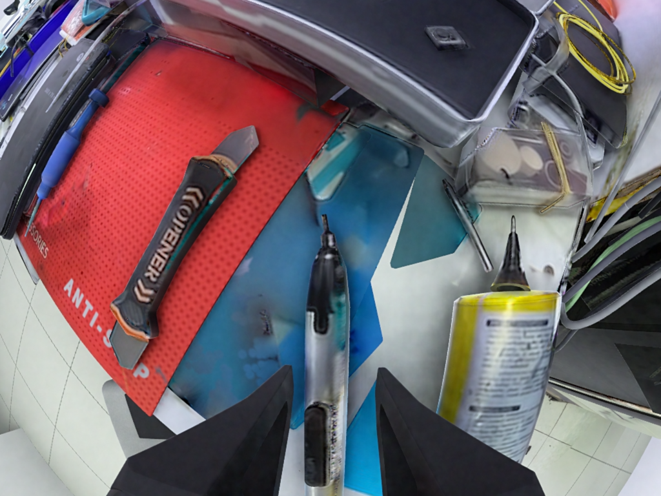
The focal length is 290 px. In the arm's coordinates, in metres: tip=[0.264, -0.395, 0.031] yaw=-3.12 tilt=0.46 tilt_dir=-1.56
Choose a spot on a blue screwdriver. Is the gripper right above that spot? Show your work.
Blue screwdriver: pixel (62, 153)
Where the gripper would land: (334, 371)
Offset right in the picture ≈ -0.183 m
Offset up in the picture ≈ 0.112 m
Picture right, in the arm's axes = (cos(yaw), sin(yaw)) = (cos(-3.12), sin(-3.12)) = (-1.000, -0.022)
Picture up, in the arm's axes = (-sin(yaw), cos(yaw)) = (0.022, -1.000)
Move = offset right * picture right + offset up * picture up = -0.183 * (-1.000, -0.022) + 0.112 * (0.022, -1.000) = (0.185, -0.108) m
New position = tip + move = (0.264, -0.395) + (0.185, -0.108) = (0.449, -0.503) m
Distance to move = sqrt(0.185^2 + (-0.108)^2) = 0.214 m
Lined up (within 0.02 m)? 0.214 >= 0.02, so no
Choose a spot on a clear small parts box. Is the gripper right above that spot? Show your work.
Clear small parts box: pixel (552, 173)
Where the gripper would land: (334, 371)
Offset right in the picture ≈ 0.103 m
Offset up in the picture ≈ 0.090 m
Picture right, in the arm's axes = (cos(yaw), sin(yaw)) = (cos(-3.12), sin(-3.12)) = (-1.000, -0.022)
Picture up, in the arm's axes = (-sin(yaw), cos(yaw)) = (0.022, -1.000)
Move = offset right * picture right + offset up * picture up = 0.103 * (-1.000, -0.022) + 0.090 * (0.022, -1.000) = (-0.101, -0.092) m
New position = tip + move = (0.264, -0.395) + (-0.101, -0.092) = (0.163, -0.487) m
Distance to move = sqrt((-0.101)^2 + (-0.092)^2) = 0.137 m
Lined up (within 0.02 m)? 0.137 >= 0.02, so no
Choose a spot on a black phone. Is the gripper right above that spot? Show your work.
Black phone: pixel (77, 101)
Where the gripper would land: (334, 371)
Offset right in the picture ≈ -0.183 m
Offset up in the picture ≈ 0.152 m
Picture right, in the arm's axes = (cos(yaw), sin(yaw)) = (cos(-3.12), sin(-3.12)) = (-1.000, -0.022)
Picture up, in the arm's axes = (-sin(yaw), cos(yaw)) = (0.022, -1.000)
Move = offset right * picture right + offset up * picture up = -0.183 * (-1.000, -0.022) + 0.152 * (0.022, -1.000) = (0.186, -0.148) m
New position = tip + move = (0.264, -0.395) + (0.186, -0.148) = (0.450, -0.543) m
Distance to move = sqrt(0.186^2 + (-0.148)^2) = 0.238 m
Lined up (within 0.02 m)? 0.238 >= 0.02, so no
